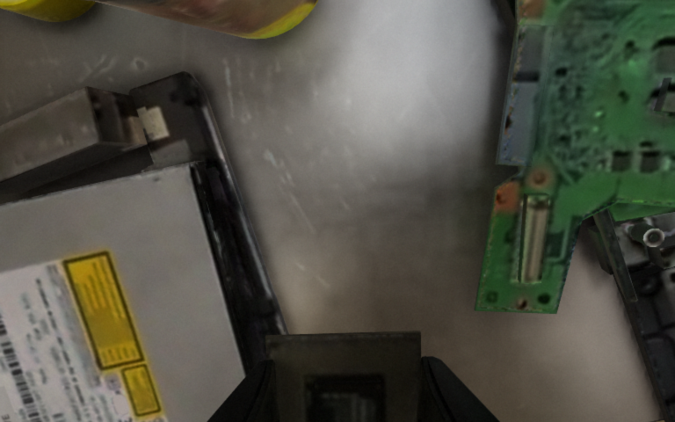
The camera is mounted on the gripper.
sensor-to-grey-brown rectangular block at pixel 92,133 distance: 0.14 metres
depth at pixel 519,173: 0.12 metres
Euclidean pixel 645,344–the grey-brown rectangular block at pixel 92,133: 0.20 metres
